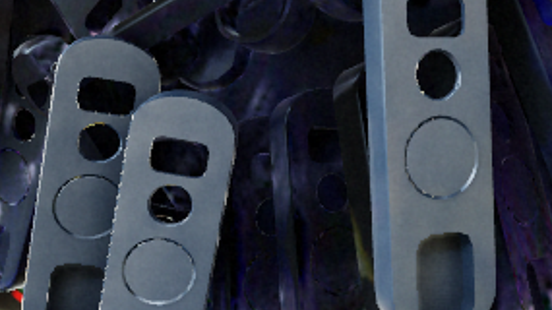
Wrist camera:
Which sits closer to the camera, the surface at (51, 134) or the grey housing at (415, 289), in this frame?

The grey housing at (415, 289) is the nearer one.

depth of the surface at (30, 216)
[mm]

The surface at (30, 216) sits about 263 millimeters away.

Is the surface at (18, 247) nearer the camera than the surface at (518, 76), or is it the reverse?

Looks like the surface at (518, 76).

